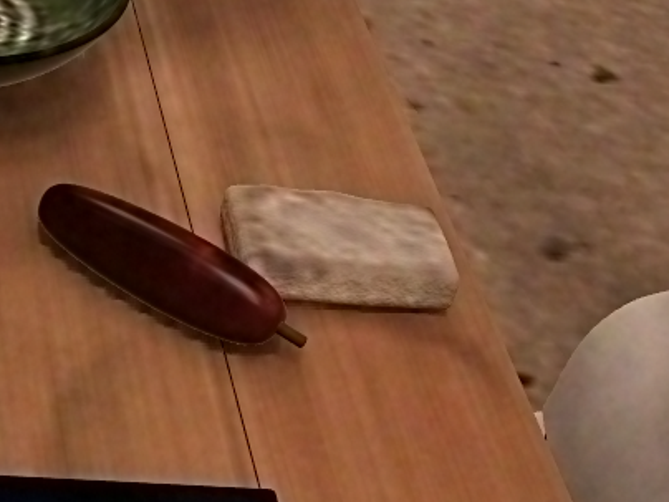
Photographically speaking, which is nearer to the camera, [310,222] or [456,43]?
[310,222]

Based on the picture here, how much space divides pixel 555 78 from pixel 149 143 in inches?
48.06

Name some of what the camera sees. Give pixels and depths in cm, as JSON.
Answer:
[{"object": "white sponge", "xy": [279, 229], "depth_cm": 100.6}]

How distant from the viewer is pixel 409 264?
1.010 metres

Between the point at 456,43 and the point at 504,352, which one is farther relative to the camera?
the point at 456,43

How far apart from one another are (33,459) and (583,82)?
147.6 cm

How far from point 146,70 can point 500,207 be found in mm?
904

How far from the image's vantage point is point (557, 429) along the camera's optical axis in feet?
4.709

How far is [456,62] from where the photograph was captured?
2229mm

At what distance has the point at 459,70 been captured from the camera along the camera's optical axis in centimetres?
221.6

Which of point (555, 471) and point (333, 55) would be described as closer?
point (555, 471)

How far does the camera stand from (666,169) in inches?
84.63

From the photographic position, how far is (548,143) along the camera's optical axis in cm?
213.5

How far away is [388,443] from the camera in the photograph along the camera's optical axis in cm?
93.2

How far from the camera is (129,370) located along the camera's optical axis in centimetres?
92.8

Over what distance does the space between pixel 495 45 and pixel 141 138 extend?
1237 mm

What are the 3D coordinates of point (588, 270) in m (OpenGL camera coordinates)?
(0.233, -0.018, -1.956)

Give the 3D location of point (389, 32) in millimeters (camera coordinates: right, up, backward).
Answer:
(59, 232, -2248)
